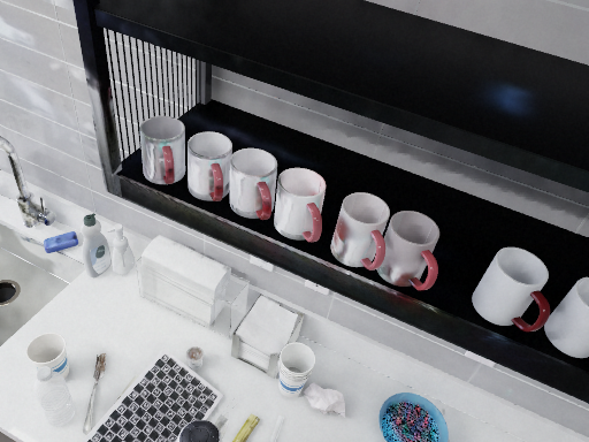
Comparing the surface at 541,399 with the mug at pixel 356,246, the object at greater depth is the surface at 541,399.
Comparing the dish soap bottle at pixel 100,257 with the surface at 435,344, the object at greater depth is the dish soap bottle at pixel 100,257.
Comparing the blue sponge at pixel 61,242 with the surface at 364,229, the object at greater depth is the blue sponge at pixel 61,242.
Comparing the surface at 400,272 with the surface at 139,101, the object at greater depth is the surface at 139,101.
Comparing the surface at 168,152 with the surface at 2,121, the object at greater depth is the surface at 2,121.
